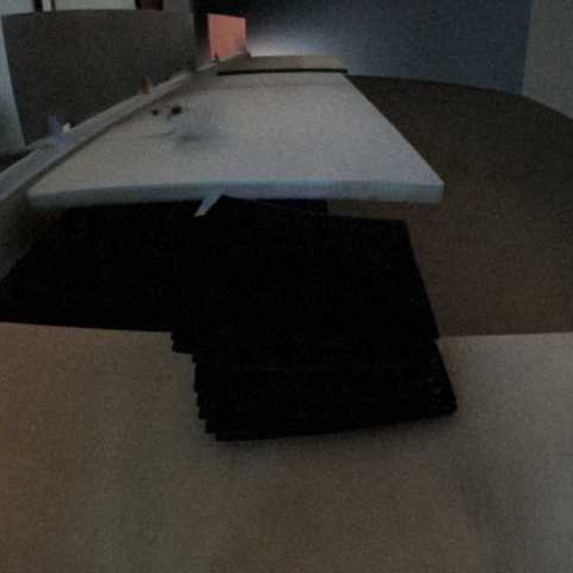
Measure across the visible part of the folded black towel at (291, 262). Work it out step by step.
Physical size: about 14.4 cm
Edges: (192, 245), (424, 286)
Apparent size = sqrt((424 - 192)^2 + (286 - 245)^2) = 236 px
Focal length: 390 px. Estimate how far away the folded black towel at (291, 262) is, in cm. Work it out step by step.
Distance = focal length * physical size / apparent size = 390 * 14.4 / 236 = 23.8 cm
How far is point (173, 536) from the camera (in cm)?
19.7
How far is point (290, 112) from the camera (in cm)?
97.8
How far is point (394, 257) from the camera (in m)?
0.26
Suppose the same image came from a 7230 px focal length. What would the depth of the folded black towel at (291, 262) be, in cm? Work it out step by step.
Distance = focal length * physical size / apparent size = 7230 * 14.4 / 236 = 441.2 cm
